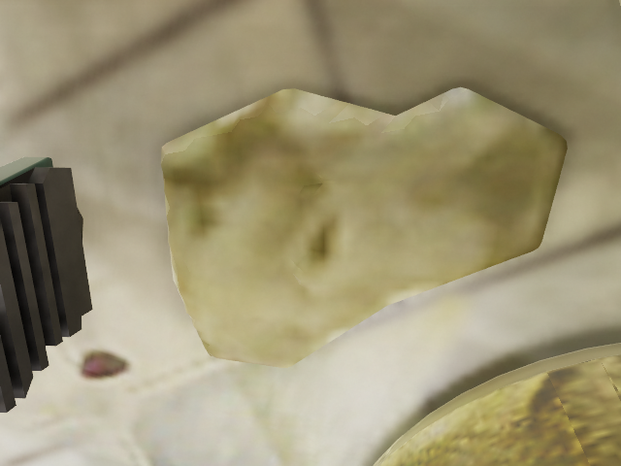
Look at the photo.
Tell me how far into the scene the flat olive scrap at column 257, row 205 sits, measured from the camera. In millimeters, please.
~94 mm.

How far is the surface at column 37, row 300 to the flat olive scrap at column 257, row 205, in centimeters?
~3.7 cm.

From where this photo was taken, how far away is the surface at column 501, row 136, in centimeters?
~8.9 cm.

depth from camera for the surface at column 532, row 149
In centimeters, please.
~9.0 cm.

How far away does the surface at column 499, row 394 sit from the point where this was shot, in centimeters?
~10.6 cm.

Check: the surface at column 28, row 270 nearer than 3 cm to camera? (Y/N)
N.

